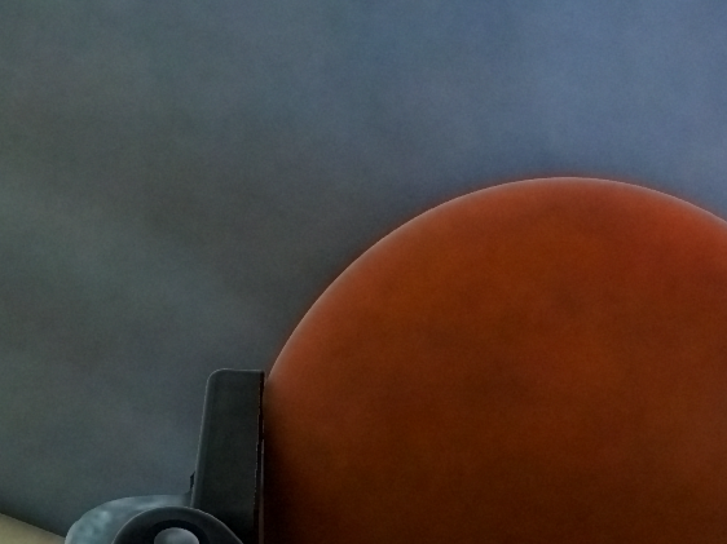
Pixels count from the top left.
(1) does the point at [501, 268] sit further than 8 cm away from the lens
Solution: yes
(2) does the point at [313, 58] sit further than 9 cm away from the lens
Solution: yes
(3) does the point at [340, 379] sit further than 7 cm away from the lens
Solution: yes
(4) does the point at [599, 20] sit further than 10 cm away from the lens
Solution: yes
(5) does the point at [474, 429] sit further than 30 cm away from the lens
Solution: no
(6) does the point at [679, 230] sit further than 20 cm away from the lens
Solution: no
